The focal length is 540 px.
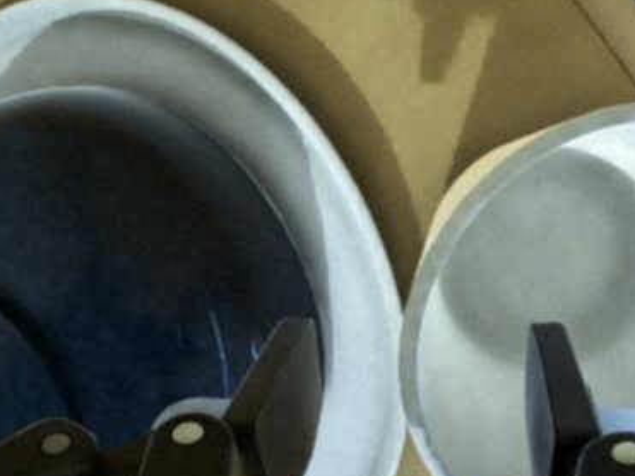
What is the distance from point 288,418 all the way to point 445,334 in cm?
7.4

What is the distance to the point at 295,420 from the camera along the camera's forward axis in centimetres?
9.1

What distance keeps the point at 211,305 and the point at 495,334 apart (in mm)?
94

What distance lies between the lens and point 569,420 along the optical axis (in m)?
0.067

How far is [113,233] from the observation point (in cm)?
13.4

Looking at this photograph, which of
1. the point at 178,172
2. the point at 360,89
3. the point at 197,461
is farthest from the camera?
the point at 360,89

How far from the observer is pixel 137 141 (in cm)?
15.1

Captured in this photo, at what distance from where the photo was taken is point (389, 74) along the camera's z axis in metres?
0.176

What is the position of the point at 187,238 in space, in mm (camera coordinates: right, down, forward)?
(-35, 1, 143)

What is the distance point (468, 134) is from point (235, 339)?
100mm

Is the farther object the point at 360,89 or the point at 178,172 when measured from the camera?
the point at 360,89

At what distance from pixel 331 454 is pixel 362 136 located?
11.8 centimetres

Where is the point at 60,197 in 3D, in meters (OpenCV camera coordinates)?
(-0.068, -0.009, 0.133)

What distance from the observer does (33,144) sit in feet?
0.454

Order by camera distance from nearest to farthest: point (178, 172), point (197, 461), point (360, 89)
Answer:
point (197, 461), point (178, 172), point (360, 89)

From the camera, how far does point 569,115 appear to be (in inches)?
6.55

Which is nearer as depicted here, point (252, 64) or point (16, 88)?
point (252, 64)

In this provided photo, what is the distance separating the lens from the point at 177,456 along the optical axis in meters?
0.065

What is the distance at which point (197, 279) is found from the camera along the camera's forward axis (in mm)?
141

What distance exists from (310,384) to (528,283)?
0.329ft

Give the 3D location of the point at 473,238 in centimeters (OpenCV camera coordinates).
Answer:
(5.1, 0.1, 17.3)
